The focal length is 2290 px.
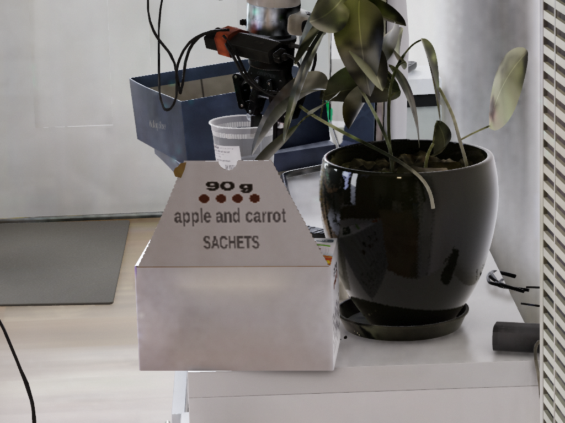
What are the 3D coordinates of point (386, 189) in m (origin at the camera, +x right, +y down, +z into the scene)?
(0.133, -0.028, 2.922)

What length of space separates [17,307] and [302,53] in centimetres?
256.7

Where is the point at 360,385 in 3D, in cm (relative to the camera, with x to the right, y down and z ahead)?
(9.8, 22.1, 290.8)

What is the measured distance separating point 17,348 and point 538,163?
6.881 ft

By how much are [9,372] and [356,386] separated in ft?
6.931

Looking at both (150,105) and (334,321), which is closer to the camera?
(334,321)

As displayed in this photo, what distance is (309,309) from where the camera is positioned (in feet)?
9.391

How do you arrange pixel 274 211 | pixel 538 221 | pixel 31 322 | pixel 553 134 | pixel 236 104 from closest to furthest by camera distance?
pixel 553 134 < pixel 274 211 < pixel 538 221 < pixel 236 104 < pixel 31 322

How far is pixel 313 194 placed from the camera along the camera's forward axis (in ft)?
12.646

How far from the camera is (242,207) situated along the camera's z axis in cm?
284.1

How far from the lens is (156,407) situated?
464.3cm

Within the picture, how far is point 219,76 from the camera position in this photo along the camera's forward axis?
13.972 ft

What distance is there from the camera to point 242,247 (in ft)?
9.373

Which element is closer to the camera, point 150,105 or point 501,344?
point 501,344

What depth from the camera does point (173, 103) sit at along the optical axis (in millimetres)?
3675

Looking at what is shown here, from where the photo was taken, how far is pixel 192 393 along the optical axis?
2.903m

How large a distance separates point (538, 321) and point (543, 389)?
0.840m
